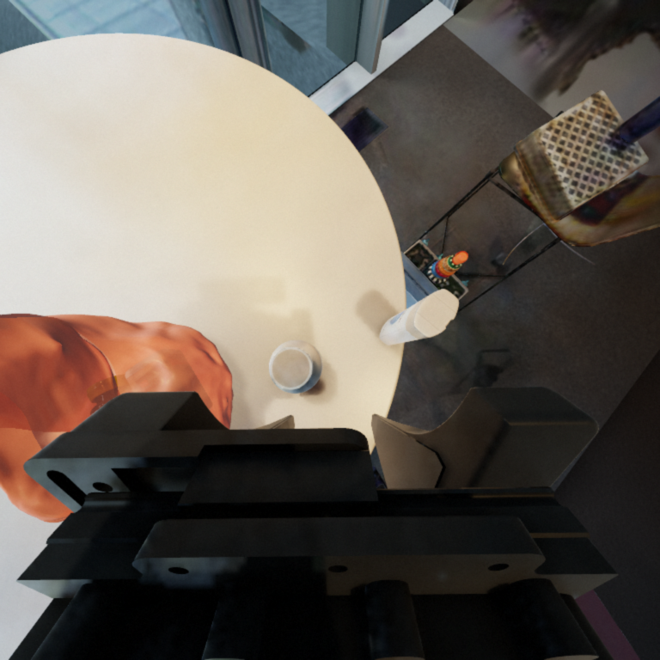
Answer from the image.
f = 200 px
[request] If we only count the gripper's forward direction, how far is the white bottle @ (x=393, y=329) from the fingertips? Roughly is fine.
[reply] 10 cm
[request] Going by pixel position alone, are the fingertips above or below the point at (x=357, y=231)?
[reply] below
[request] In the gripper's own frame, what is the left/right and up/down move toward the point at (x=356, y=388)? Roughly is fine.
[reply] 3 cm right, 7 cm down
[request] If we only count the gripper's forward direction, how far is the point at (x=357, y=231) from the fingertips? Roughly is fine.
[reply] 24 cm
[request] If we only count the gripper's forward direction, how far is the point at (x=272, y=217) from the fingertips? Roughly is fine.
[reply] 25 cm
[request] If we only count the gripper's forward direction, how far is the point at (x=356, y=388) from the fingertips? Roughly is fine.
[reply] 11 cm
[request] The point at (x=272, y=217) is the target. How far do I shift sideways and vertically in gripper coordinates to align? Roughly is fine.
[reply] 9 cm left, 14 cm up
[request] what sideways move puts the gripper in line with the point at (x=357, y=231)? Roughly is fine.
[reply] 4 cm right
